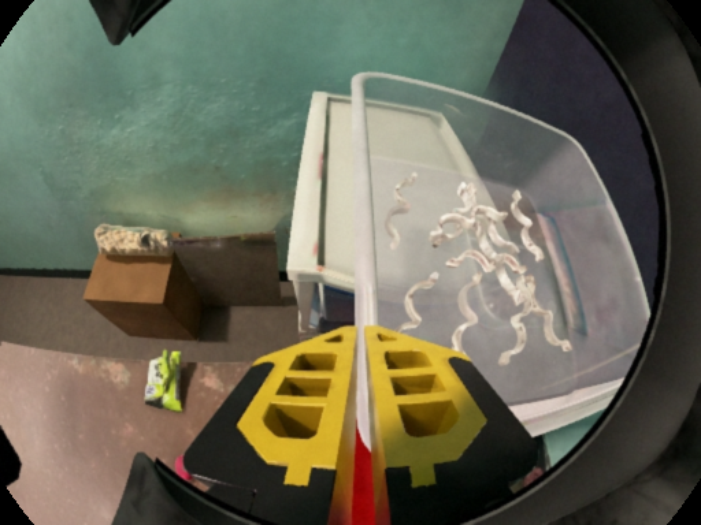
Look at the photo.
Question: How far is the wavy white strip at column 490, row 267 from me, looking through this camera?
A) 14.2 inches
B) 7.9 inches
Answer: B)

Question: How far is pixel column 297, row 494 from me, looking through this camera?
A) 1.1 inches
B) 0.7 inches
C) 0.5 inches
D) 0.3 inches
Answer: A)

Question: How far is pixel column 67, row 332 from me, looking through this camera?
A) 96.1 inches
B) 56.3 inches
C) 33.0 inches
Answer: C)

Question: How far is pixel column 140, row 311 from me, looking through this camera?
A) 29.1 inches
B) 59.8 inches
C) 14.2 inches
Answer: A)

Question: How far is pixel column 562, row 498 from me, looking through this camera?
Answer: 0.4 inches

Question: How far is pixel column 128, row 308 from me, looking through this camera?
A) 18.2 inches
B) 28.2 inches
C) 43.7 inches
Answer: B)

